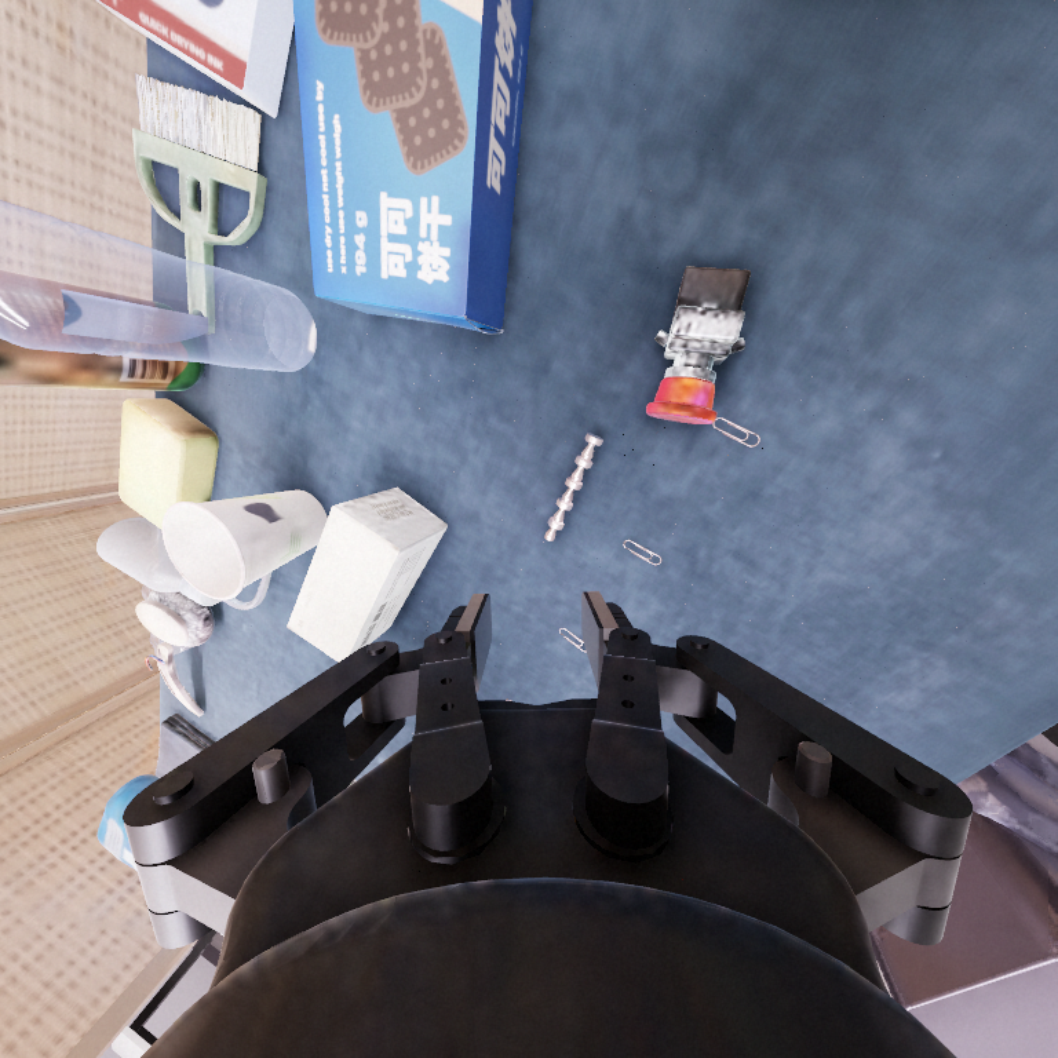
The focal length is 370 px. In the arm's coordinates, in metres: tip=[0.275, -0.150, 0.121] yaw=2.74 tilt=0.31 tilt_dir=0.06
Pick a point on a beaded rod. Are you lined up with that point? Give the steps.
Beaded rod: pixel (564, 504)
Going straight down, the gripper lands at: (582, 527)
Offset right in the picture: about -0.010 m
Offset up in the picture: about 0.019 m
Picture right, in the arm's axes = (cos(yaw), sin(yaw)) = (cos(2.74), sin(2.74)) = (-0.920, 0.391)
Picture up, in the arm's axes = (-sin(yaw), cos(yaw)) = (-0.391, -0.920)
Move = offset right * picture right + offset up * picture up = -0.010 * (-0.920, 0.391) + 0.019 * (-0.391, -0.920) = (0.002, -0.021) m
New position = tip + move = (0.275, -0.150) + (0.002, -0.021) = (0.277, -0.171) m
Length of the move = sqrt(0.002^2 + (-0.021)^2) = 0.021 m
Lined up (within 0.02 m)? 0.021 >= 0.02, so no
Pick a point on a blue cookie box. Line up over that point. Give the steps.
Blue cookie box: pixel (416, 84)
Going straight down, the gripper lands at: (582, 527)
Offset right in the picture: about -0.070 m
Offset up in the picture: about 0.222 m
Picture right, in the arm's axes = (cos(yaw), sin(yaw)) = (cos(2.74), sin(2.74)) = (-0.920, 0.391)
Picture up, in the arm's axes = (-sin(yaw), cos(yaw)) = (-0.391, -0.920)
Move = offset right * picture right + offset up * picture up = -0.070 * (-0.920, 0.391) + 0.222 * (-0.391, -0.920) = (-0.022, -0.232) m
New position = tip + move = (0.275, -0.150) + (-0.022, -0.232) = (0.253, -0.382) m
Length of the move = sqrt((-0.022)^2 + (-0.232)^2) = 0.233 m
Lined up to begin with (within 0.02 m)? 0.233 >= 0.02, so no
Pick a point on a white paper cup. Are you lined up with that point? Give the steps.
White paper cup: pixel (232, 555)
Going straight down, the gripper lands at: (582, 527)
Offset right in the picture: about -0.278 m
Offset up in the picture: about -0.026 m
Picture right, in the arm's axes = (cos(yaw), sin(yaw)) = (cos(2.74), sin(2.74)) = (-0.920, 0.391)
Picture up, in the arm's axes = (-sin(yaw), cos(yaw)) = (-0.391, -0.920)
Move = offset right * picture right + offset up * picture up = -0.278 * (-0.920, 0.391) + (-0.026) * (-0.391, -0.920) = (0.266, -0.085) m
New position = tip + move = (0.275, -0.150) + (0.266, -0.085) = (0.541, -0.235) m
Length of the move = sqrt(0.266^2 + (-0.085)^2) = 0.279 m
Lined up (within 0.02 m)? 0.279 >= 0.02, so no
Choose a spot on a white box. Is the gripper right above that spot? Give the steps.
White box: pixel (347, 597)
Going straight down, the gripper lands at: (582, 527)
Offset right in the picture: about -0.158 m
Offset up in the picture: about -0.043 m
Picture right, in the arm's axes = (cos(yaw), sin(yaw)) = (cos(2.74), sin(2.74)) = (-0.920, 0.391)
Picture up, in the arm's axes = (-sin(yaw), cos(yaw)) = (-0.391, -0.920)
Move = offset right * picture right + offset up * picture up = -0.158 * (-0.920, 0.391) + (-0.043) * (-0.391, -0.920) = (0.162, -0.022) m
New position = tip + move = (0.275, -0.150) + (0.162, -0.022) = (0.437, -0.172) m
Length of the move = sqrt(0.162^2 + (-0.022)^2) = 0.163 m
Lined up (within 0.02 m)? 0.163 >= 0.02, so no
